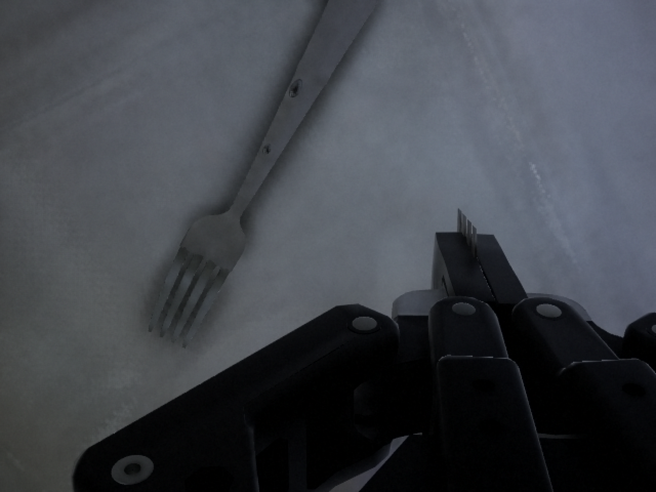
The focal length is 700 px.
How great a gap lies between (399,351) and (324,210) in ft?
0.742

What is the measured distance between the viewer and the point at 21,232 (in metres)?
0.320

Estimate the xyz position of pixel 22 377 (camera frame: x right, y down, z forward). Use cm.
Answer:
(-14.6, 6.3, 33.2)

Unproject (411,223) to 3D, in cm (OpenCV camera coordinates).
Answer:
(4.2, -1.1, 35.4)

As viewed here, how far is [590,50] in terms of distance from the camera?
28.9cm

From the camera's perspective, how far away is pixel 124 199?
326 mm

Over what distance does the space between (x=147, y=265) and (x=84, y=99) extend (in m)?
0.081

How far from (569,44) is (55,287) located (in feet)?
0.840

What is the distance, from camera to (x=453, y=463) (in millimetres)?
82

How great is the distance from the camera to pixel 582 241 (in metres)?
0.359

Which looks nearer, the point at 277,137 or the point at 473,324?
the point at 473,324

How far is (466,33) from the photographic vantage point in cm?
33.4

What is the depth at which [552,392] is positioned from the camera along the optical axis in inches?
4.24

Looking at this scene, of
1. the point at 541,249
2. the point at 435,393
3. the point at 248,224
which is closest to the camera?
the point at 435,393

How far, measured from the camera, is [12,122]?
12.09 inches

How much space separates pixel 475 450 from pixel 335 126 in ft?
0.879

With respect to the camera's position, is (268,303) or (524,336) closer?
(524,336)
